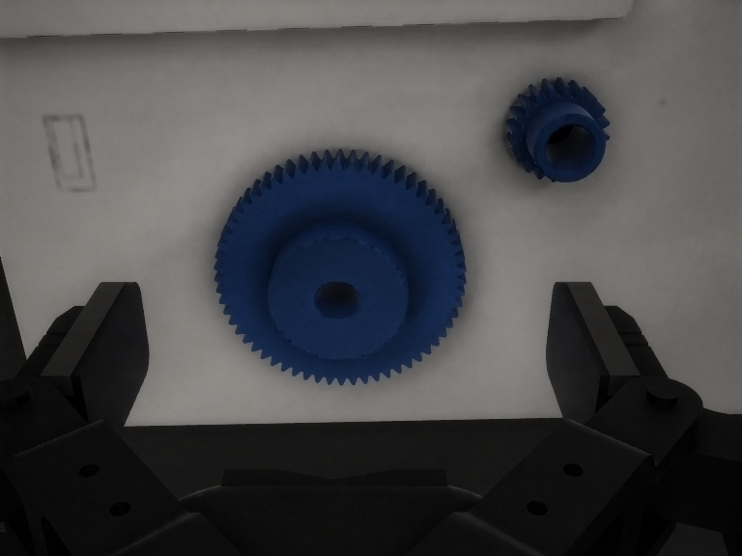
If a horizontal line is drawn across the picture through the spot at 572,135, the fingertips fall below it.
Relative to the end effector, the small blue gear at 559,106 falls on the right.
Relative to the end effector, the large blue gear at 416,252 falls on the right.
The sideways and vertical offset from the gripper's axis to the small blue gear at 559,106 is 4.7 cm to the right and 3.8 cm up.
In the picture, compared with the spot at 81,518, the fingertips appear higher.
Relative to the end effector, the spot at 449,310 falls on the right.
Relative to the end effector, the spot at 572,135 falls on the right.
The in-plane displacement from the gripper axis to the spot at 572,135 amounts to 5.3 cm to the right and 2.8 cm up.
